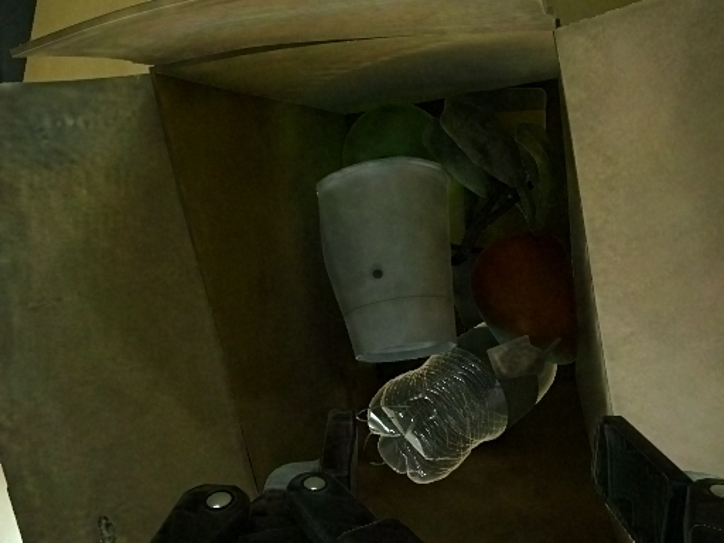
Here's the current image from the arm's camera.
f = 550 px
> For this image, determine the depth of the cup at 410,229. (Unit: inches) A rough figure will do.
12 in
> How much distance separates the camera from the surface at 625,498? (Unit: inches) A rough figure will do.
5 in
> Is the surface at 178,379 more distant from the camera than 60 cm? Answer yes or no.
no
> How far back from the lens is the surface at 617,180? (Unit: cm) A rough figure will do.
18 cm
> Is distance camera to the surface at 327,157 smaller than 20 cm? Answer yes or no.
no
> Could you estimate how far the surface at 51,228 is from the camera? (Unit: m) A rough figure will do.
0.21 m
